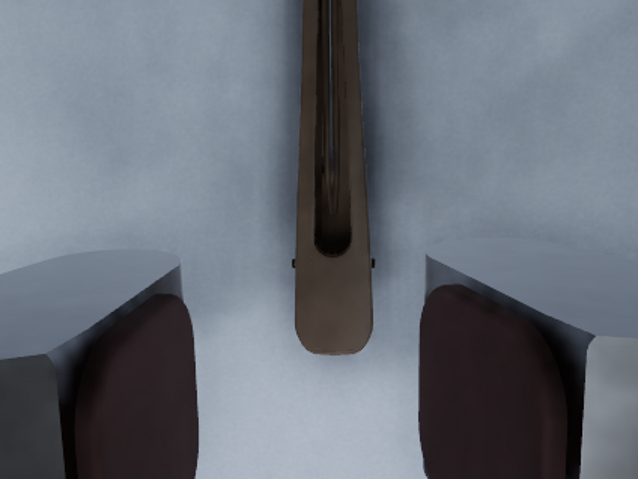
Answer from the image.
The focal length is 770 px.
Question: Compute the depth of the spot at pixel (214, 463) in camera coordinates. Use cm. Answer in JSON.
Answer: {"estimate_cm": 15.4}

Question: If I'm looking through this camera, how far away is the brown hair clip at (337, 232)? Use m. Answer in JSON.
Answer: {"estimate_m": 0.137}

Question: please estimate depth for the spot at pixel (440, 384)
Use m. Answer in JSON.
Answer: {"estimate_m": 0.100}

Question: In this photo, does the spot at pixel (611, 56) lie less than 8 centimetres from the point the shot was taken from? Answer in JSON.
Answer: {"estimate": false}

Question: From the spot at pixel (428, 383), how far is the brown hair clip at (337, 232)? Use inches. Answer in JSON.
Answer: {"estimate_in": 1.6}

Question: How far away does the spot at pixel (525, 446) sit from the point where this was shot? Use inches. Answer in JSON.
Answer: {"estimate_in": 3.2}

